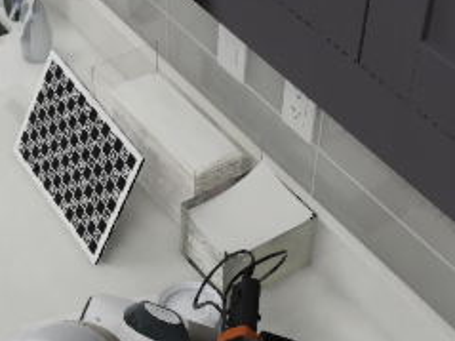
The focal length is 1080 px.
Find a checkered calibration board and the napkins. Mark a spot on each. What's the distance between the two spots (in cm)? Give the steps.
Checkered calibration board: at (80, 159), depth ≈ 171.9 cm
Napkins: at (248, 227), depth ≈ 163.4 cm
Difference across the image ≈ 28.5 cm
Depth difference = 171.9 - 163.4 = 8.5 cm
Distance = √(difference across the image² + depth difference²) = √(28.5² + 8.5²) = 29.7 cm
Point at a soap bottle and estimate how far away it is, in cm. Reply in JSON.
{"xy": [35, 39], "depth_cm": 200.8}
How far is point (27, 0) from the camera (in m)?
1.973
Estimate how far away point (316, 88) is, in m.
0.989
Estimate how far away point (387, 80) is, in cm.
89.7
